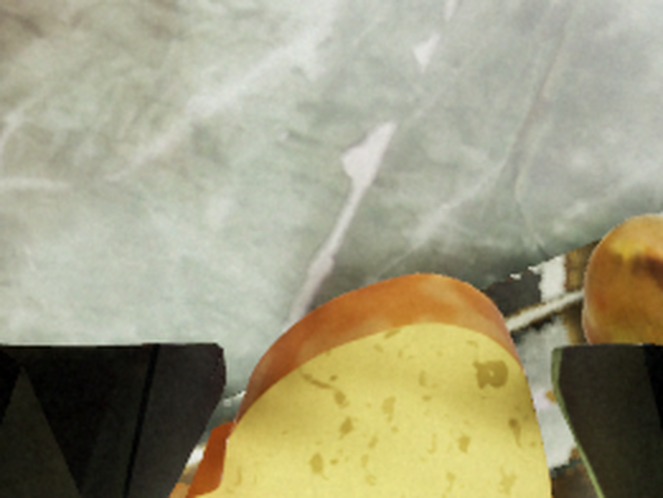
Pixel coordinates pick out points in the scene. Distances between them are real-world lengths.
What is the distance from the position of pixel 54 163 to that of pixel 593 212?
16.9cm

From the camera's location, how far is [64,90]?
0.500 ft

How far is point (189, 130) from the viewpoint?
0.146 m

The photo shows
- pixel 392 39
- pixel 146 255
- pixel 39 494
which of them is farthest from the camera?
pixel 146 255

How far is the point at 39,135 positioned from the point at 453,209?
13.3cm

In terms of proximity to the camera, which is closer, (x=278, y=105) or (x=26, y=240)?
(x=278, y=105)

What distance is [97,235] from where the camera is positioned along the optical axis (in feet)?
0.525

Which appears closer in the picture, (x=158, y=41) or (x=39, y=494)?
(x=39, y=494)

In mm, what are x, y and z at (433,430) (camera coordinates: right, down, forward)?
(27, 42, 111)

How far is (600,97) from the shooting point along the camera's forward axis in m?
0.114

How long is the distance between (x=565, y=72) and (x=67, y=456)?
139mm

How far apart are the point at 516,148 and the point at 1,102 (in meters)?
0.163

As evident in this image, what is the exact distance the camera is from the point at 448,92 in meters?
0.124

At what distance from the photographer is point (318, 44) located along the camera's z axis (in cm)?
13.0

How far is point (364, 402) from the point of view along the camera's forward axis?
11.2 cm

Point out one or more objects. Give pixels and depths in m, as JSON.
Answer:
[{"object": "bread slice", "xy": [359, 407], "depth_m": 0.113}]

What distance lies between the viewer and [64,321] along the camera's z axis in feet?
0.555

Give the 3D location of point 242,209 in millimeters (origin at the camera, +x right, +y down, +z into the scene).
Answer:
(-25, -14, 147)
